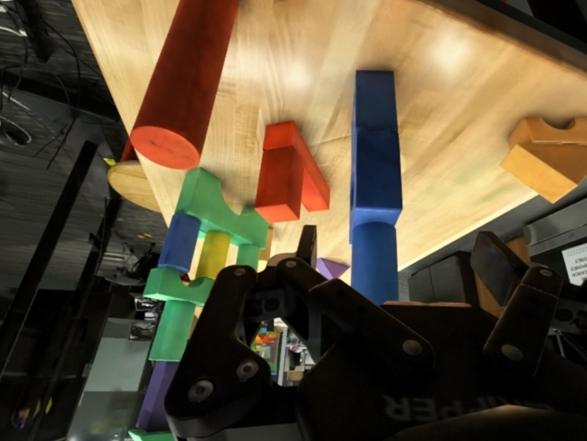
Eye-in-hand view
What distance separates the long red block at (310, 200) from the wooden triangular roof block at (572, 168)? Answer in centimeters. Roughly is fine. Answer in a sentence. Answer: The actual distance between the long red block at (310, 200) and the wooden triangular roof block at (572, 168) is close to 31 cm.
Estimate depth: the wooden arch block at (529, 131). Answer in centimeters. Roughly is fine. Answer in a sentence. Answer: In this image, the depth of the wooden arch block at (529, 131) is roughly 29 cm.
Tell me: the long red block at (310, 200) or the wooden triangular roof block at (572, 168), which is nearer the camera? Answer in a sentence. Answer: In the comparison between the long red block at (310, 200) and the wooden triangular roof block at (572, 168), the closer to the camera is the wooden triangular roof block.
Which sits closer to the camera, the red cylinder at (194, 26) or the upright red block at (285, 162), in this frame? Answer in a sentence. Answer: Between the upright red block at (285, 162) and the red cylinder at (194, 26), the nearer to the camera turns out to be the red cylinder.
